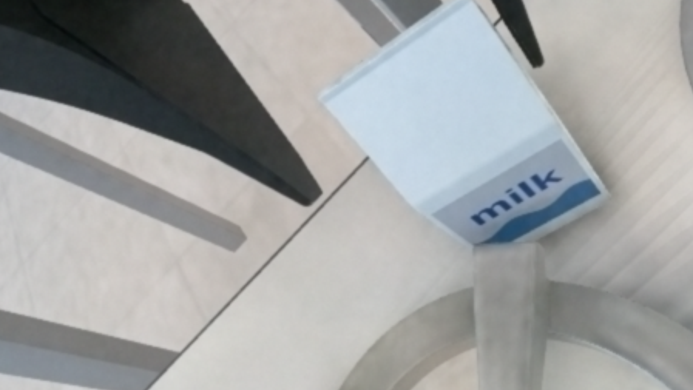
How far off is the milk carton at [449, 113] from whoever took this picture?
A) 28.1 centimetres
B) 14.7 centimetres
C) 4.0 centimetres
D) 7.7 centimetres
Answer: B) 14.7 centimetres
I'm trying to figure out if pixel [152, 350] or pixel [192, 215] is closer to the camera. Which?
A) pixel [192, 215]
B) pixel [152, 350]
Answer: B) pixel [152, 350]
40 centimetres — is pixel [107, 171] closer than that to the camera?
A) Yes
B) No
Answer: B) No
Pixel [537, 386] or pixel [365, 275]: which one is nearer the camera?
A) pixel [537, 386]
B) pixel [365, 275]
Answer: A) pixel [537, 386]
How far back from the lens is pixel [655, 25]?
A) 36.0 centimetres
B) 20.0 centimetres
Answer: B) 20.0 centimetres
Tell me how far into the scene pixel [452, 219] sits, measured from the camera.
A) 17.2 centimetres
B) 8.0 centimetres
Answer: A) 17.2 centimetres
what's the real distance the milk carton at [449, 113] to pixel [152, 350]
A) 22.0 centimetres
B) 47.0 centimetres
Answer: B) 47.0 centimetres
